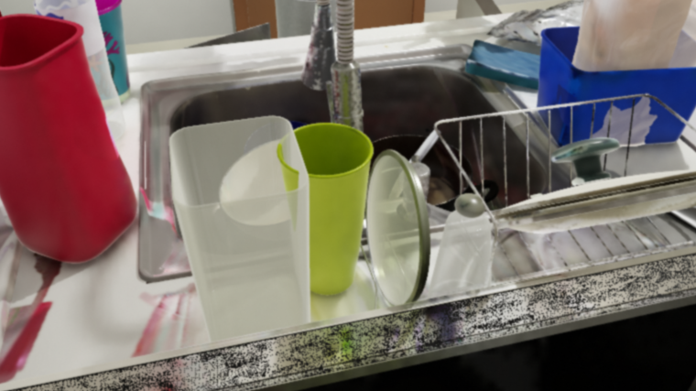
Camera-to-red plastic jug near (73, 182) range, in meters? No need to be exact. 0.57 m.
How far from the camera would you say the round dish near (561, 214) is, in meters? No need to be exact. 0.50 m.
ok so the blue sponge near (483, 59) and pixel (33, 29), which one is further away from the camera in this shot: The blue sponge near (483, 59).
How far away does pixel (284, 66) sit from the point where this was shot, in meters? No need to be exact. 0.93 m.
